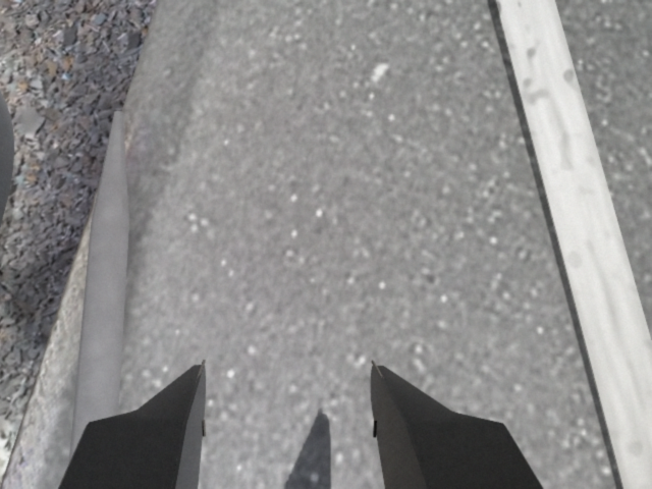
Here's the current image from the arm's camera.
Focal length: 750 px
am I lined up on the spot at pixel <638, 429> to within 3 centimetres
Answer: Nope
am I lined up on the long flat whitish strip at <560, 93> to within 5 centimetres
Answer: Nope
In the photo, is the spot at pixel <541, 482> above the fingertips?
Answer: Nope
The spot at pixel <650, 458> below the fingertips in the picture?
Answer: Yep
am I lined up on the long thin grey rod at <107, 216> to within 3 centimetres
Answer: Nope
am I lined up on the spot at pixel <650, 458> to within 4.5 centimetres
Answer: Nope
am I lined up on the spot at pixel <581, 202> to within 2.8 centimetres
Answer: Nope
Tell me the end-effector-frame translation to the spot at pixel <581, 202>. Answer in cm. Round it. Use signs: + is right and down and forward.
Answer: [6, -2, 4]
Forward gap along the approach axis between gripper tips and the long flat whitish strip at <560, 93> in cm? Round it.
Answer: 5
